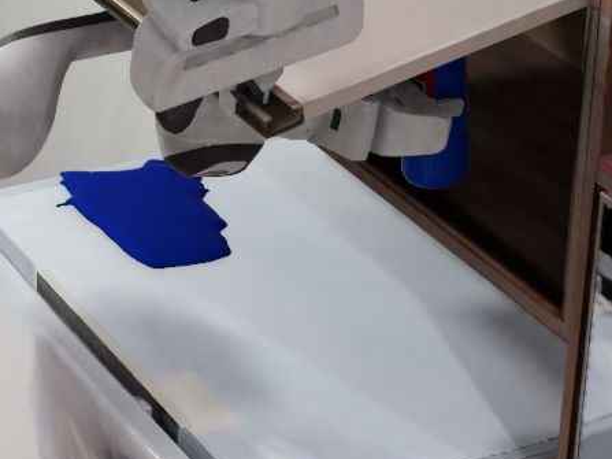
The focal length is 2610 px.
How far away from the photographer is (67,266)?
2807mm

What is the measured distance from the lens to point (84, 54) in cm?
246.9

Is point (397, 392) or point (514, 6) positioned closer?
point (514, 6)

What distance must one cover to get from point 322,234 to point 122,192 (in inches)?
9.15

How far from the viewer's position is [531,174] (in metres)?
2.651

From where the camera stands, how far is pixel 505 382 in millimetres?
2654

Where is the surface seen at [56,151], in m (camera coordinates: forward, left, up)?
(4.209, 0.402, 0.126)

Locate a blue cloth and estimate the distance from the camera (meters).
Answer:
[136,203], 2.917 meters

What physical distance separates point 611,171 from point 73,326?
705 millimetres

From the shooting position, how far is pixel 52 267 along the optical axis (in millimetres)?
2803

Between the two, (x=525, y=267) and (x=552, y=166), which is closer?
(x=525, y=267)

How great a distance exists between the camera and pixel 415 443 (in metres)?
2.548

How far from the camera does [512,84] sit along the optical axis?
2.833 metres

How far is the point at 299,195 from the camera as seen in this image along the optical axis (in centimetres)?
297.9

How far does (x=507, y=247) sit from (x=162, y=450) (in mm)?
384

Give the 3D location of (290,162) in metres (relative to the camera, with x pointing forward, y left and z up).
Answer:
(3.049, 0.018, 0.078)

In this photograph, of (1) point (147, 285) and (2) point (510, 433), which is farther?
(1) point (147, 285)

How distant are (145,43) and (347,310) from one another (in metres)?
0.776
